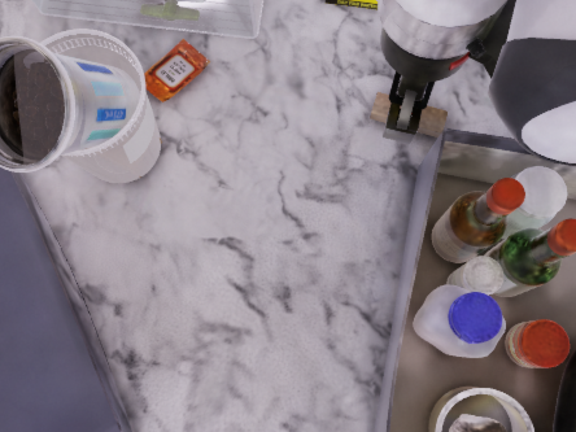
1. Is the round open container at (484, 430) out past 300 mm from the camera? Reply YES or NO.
YES.
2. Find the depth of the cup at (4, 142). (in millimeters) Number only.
523
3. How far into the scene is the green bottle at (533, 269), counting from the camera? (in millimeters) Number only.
548
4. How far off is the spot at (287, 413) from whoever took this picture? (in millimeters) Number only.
632
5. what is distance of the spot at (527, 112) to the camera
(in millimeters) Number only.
352
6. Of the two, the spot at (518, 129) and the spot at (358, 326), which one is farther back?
spot at (358, 326)
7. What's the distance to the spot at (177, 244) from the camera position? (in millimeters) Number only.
673
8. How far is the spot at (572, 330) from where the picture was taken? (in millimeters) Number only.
640
